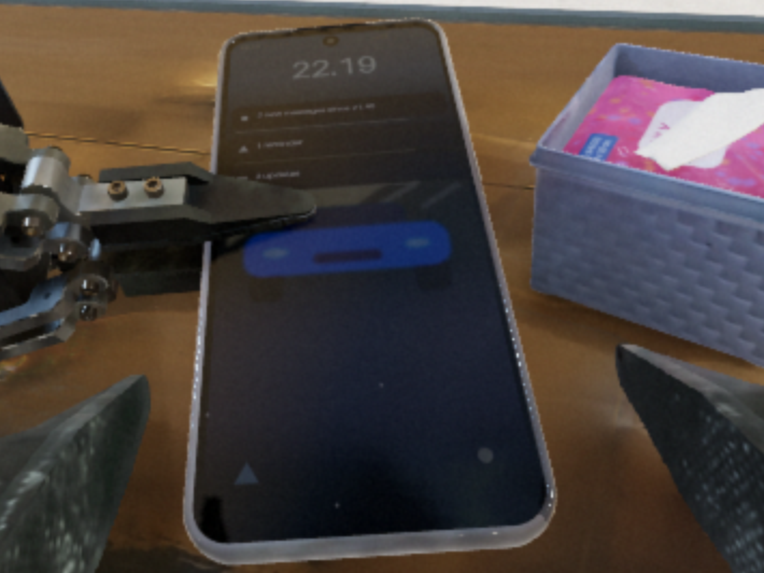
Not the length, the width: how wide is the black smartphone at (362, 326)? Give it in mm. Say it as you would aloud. eighty millimetres
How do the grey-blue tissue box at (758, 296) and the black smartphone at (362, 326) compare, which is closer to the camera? the black smartphone
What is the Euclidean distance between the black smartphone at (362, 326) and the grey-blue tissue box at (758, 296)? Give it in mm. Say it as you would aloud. two hundred eleven millimetres
